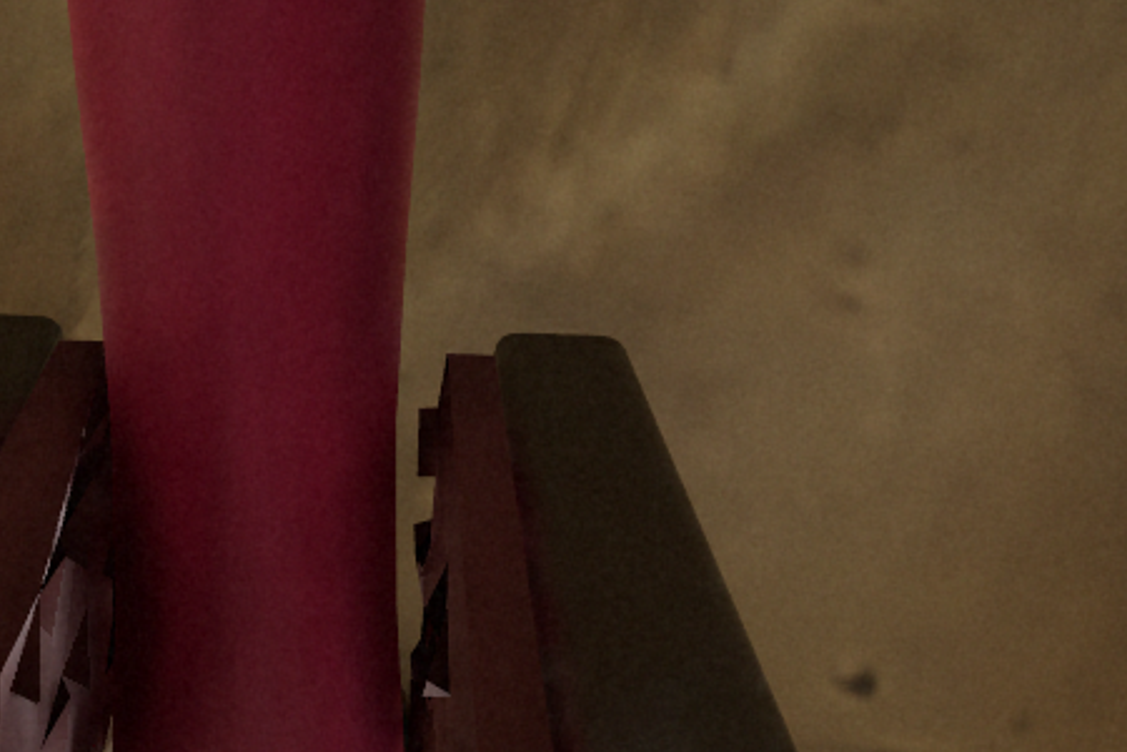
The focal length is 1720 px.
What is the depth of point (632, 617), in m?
0.050
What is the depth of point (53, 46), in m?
0.231
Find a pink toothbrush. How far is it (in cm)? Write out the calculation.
Position in the image: (241, 725)
Edges: (102, 336), (400, 330)
Size in pixels = √((400 - 102)² + (336 - 330)²) = 298 px
Real size ≈ 1.1 cm
Depth = focal length × real size / size in pixels = 1720 × 1.1 / 298 = 6.3 cm
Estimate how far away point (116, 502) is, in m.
0.064
